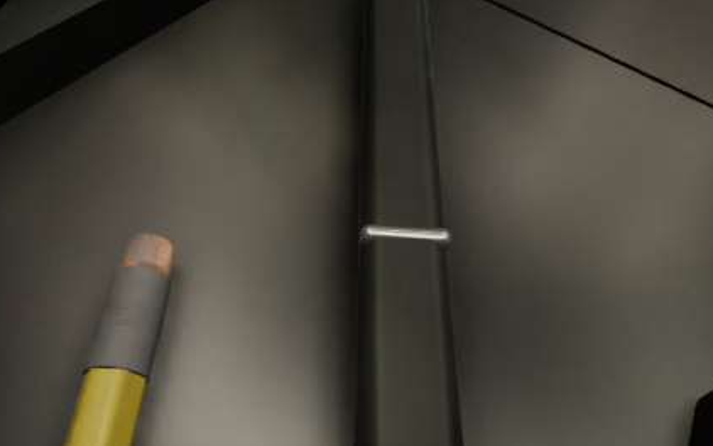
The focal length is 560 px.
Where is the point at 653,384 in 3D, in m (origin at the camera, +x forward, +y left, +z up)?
(0.077, -0.041, -0.022)

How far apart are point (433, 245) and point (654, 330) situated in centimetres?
3.6

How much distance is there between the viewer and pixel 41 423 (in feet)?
0.227

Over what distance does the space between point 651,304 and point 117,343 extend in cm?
7.5

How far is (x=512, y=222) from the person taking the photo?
92 millimetres

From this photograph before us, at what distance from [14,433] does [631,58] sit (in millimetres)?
126

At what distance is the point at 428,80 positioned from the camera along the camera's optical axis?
9.7 cm

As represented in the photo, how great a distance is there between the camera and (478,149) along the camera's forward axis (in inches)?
3.96

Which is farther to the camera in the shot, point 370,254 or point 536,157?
point 536,157

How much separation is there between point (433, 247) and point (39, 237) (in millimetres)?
58

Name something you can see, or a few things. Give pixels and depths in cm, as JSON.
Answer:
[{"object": "black pen", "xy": [396, 78], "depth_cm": 9.6}, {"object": "yellow pencil", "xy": [105, 406], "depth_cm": 6.4}]

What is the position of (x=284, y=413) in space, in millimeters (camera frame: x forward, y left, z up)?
(72, 9, -24)

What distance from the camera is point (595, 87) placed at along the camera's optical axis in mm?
113

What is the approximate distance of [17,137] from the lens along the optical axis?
9.5cm

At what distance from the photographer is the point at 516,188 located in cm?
9.6

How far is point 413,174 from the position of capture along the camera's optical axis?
0.084 meters
